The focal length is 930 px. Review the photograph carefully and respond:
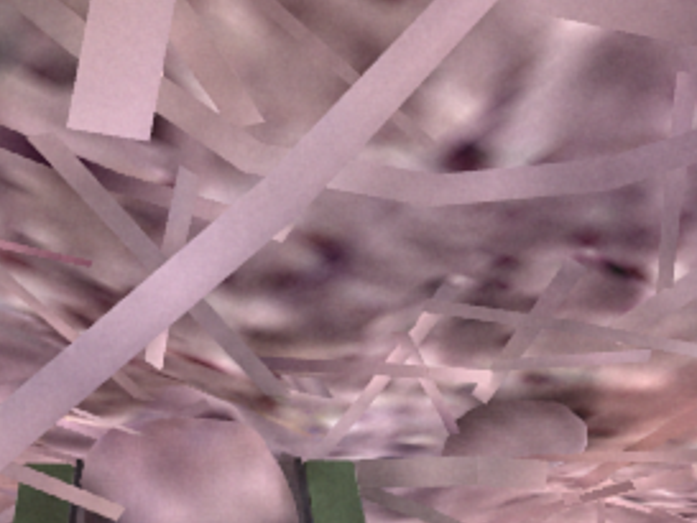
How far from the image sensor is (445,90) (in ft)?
0.358

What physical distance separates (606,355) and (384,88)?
0.093m

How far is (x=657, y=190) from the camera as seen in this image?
13.9cm

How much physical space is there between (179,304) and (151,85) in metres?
0.034

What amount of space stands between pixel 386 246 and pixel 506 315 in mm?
19

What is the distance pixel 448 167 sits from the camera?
0.118 metres

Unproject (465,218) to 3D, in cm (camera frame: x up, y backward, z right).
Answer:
(0.6, -13.0, 1.5)

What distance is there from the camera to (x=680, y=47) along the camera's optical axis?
0.111 metres

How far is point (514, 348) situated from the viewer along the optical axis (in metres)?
0.163

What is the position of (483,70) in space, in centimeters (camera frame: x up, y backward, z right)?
(2.1, -10.8, 1.4)

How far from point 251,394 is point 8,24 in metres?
0.085

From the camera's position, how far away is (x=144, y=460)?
0.119m

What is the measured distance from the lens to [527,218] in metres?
0.135

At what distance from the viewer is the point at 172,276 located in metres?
0.066

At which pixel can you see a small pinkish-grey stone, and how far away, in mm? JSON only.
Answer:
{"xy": [225, 508], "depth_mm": 120}
